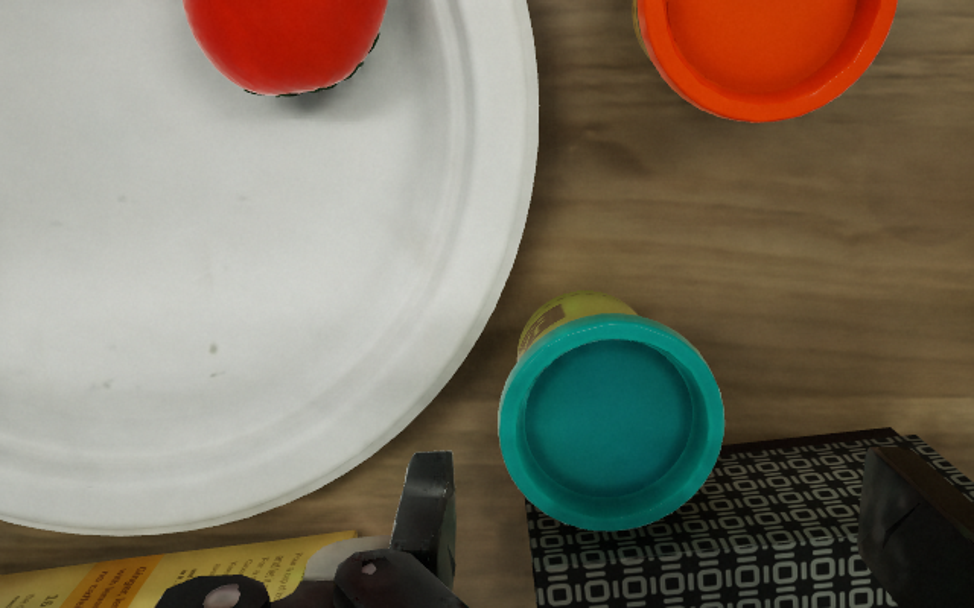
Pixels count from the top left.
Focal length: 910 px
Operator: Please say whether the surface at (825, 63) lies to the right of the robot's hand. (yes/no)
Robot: Yes.
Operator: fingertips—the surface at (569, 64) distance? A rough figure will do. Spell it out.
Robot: Eleven centimetres.
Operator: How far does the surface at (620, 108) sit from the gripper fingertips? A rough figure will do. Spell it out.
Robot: Eleven centimetres.
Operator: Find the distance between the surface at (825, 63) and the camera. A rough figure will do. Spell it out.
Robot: Nineteen centimetres.
